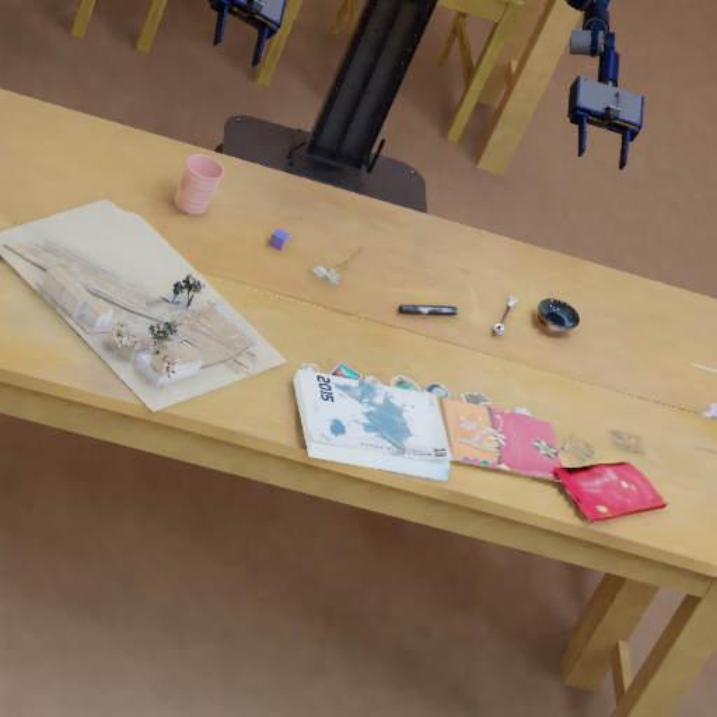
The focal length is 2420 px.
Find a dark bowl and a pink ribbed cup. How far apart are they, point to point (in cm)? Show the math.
Dark bowl: pixel (553, 321), depth ≈ 496.1 cm
Pink ribbed cup: pixel (198, 196), depth ≈ 478.4 cm
Gap across the image ≈ 75.8 cm
Depth gap = 496.1 - 478.4 = 17.7 cm
Total distance = √(gap across the image² + depth gap²) = √(75.8² + 17.7²) = 77.8 cm
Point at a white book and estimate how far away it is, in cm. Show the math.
Position in the image: (352, 416)
Opposite edges: (300, 412), (446, 438)
Size in pixels = √((446 - 300)² + (438 - 412)²) = 148 px
True size ≈ 28.4 cm
Distance = focal length × true size / size in pixels = 2420 × 28.4 / 148 = 464.4 cm
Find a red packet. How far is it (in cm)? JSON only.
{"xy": [602, 481], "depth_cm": 462.0}
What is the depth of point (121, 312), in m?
4.50
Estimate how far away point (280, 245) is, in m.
4.83
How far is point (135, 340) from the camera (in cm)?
440.3
